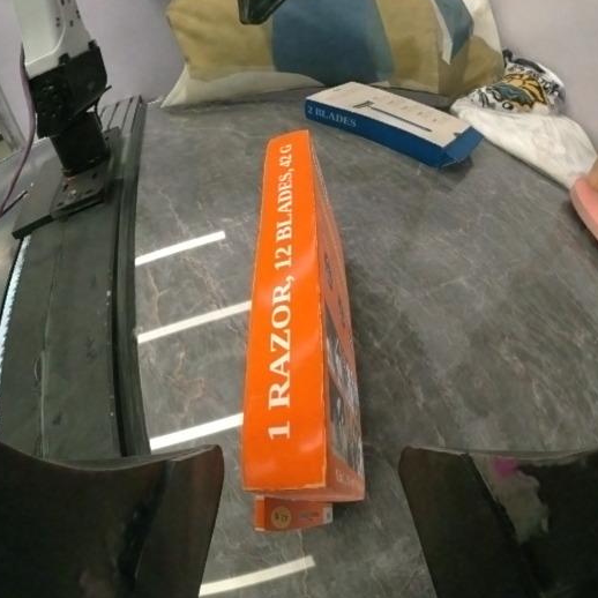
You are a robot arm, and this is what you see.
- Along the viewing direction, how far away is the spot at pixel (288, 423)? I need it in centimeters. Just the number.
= 8.2
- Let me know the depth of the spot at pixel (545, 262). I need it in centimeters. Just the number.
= 26.1
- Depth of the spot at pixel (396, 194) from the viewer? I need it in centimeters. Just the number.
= 30.6
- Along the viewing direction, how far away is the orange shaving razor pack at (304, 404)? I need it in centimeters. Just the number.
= 8.3
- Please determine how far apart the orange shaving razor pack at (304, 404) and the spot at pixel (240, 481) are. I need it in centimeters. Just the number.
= 10.9
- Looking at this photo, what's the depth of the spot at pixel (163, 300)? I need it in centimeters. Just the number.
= 23.3
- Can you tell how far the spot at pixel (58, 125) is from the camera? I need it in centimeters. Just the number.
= 26.0
